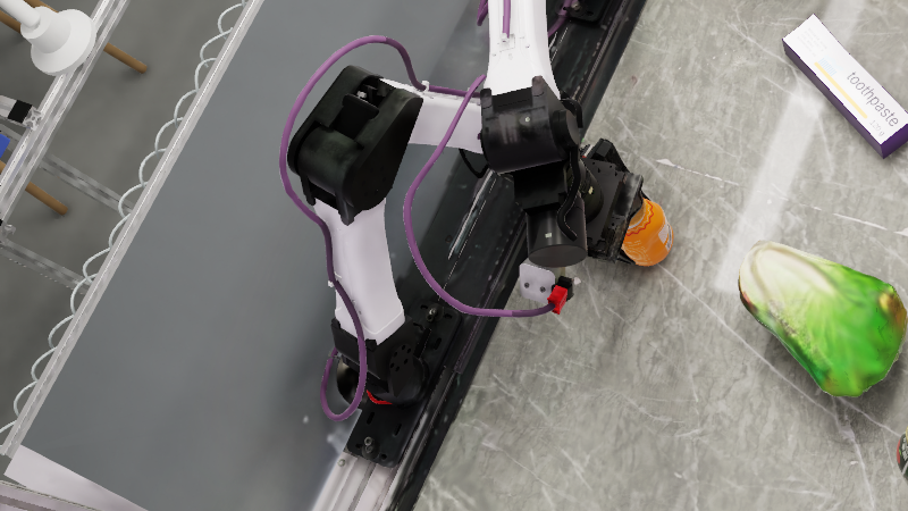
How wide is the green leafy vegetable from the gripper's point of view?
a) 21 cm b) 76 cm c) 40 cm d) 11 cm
d) 11 cm
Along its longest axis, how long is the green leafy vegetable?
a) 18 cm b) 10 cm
a) 18 cm
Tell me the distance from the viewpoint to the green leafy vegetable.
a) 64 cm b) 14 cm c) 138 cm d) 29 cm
c) 138 cm
